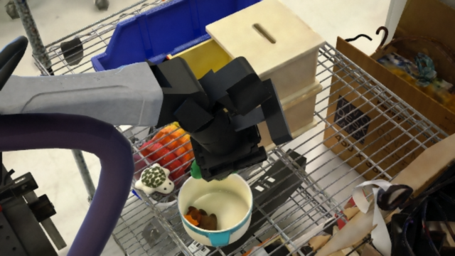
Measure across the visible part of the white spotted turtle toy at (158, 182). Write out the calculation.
True size ≈ 6.6 cm
Opposite edges: (141, 172), (172, 190)
Size in pixels = √((172 - 141)² + (190 - 172)²) = 36 px
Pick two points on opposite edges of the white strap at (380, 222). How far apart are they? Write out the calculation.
True size ≈ 10.4 cm
Opposite edges: (380, 253), (382, 179)
Size in pixels = √((382 - 380)² + (253 - 179)²) = 74 px
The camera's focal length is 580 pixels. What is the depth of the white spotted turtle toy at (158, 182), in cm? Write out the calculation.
Depth = focal length × true size / size in pixels = 580 × 6.6 / 36 = 106.3 cm
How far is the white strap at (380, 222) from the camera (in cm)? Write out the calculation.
Depth = focal length × true size / size in pixels = 580 × 10.4 / 74 = 81.5 cm
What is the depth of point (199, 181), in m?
1.020
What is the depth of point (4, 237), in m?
0.946
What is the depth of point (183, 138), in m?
1.588
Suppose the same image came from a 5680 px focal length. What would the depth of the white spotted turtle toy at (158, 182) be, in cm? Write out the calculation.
Depth = focal length × true size / size in pixels = 5680 × 6.6 / 36 = 1041.3 cm
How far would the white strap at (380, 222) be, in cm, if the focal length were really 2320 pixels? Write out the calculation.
Depth = focal length × true size / size in pixels = 2320 × 10.4 / 74 = 326.1 cm
